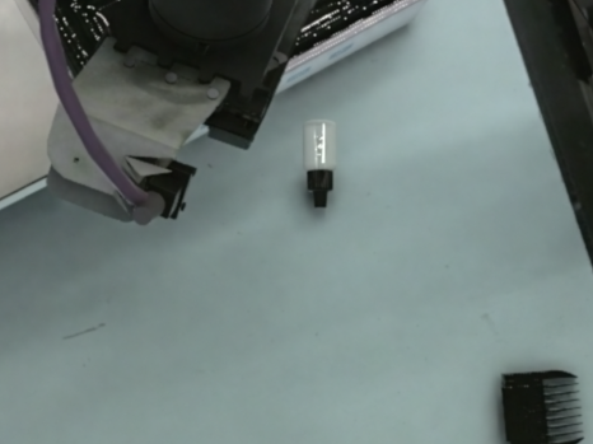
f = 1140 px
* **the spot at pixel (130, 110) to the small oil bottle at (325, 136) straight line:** 23 centimeters
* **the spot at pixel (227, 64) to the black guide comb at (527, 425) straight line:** 32 centimeters
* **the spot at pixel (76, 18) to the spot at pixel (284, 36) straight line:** 19 centimeters
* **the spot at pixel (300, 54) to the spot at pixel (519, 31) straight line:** 17 centimeters
